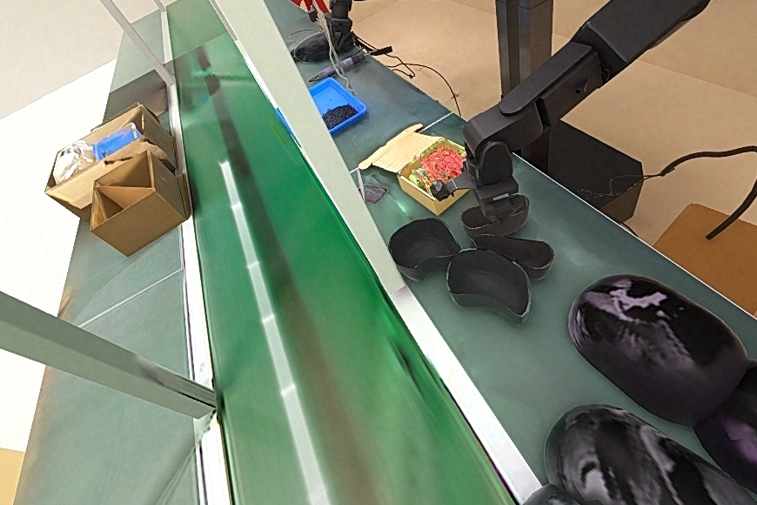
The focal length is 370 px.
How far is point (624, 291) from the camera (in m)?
0.529
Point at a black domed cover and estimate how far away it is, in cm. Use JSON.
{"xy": [631, 501], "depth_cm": 38.5}
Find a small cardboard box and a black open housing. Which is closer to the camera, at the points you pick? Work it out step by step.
Small cardboard box: pixel (123, 202), depth ~ 123.5 cm
Black open housing: pixel (488, 269), depth ~ 71.0 cm
Compare the depths: 71.0 < 123.5
Closer to the camera: black open housing
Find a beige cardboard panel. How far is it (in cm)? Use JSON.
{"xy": [409, 145], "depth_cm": 99.9}
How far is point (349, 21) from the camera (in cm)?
117.9
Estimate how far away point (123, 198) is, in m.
1.211
